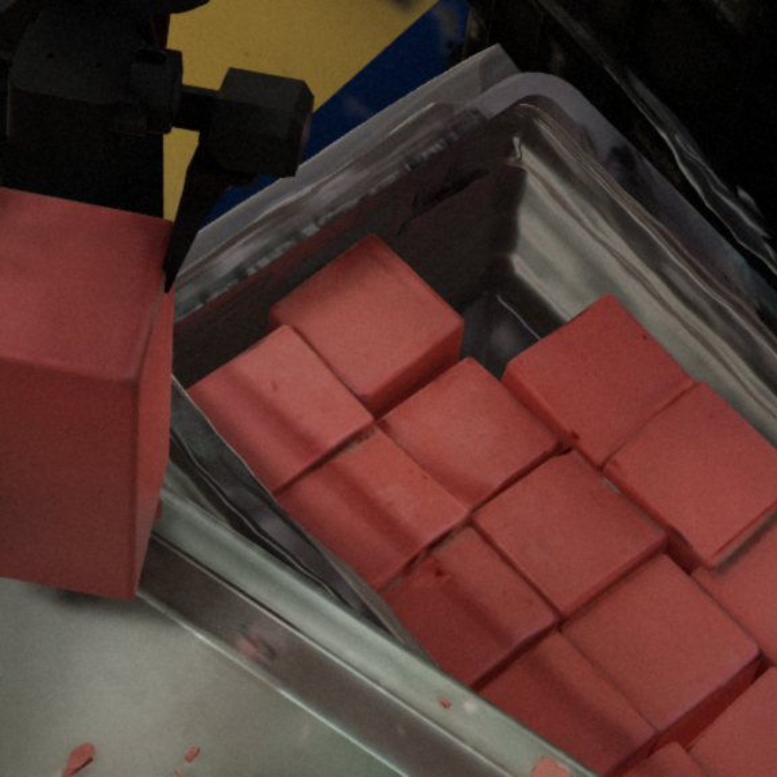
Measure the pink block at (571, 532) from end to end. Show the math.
True span ≈ 8.9 cm
Edges: (525, 476), (614, 585)
Span in the image = √((614 - 525)² + (585 - 476)²) = 141 px
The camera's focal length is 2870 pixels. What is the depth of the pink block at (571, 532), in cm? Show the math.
Depth = focal length · true span / span in the image = 2870 · 8.9 / 141 = 181.2 cm
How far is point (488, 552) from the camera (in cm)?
174.3
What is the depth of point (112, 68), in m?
1.170
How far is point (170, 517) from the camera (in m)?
1.452
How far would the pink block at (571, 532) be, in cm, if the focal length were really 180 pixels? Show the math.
Depth = focal length · true span / span in the image = 180 · 8.9 / 141 = 11.4 cm
